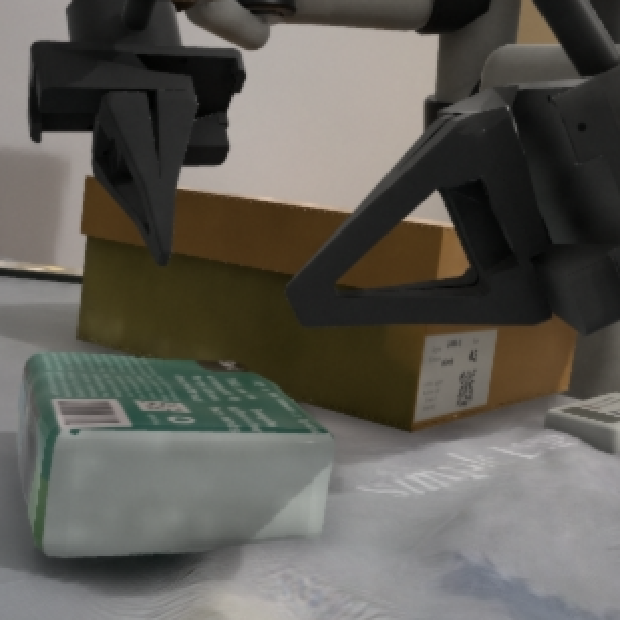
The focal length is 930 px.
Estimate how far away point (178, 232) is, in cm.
60.3
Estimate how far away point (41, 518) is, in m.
0.288
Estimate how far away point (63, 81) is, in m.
0.428
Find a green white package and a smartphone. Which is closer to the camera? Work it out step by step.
Green white package: at (240, 459), depth ≈ 30.6 cm
Smartphone: at (71, 276), depth ≈ 97.4 cm
Compare the depths: 30.6 < 97.4
Closer: green white package
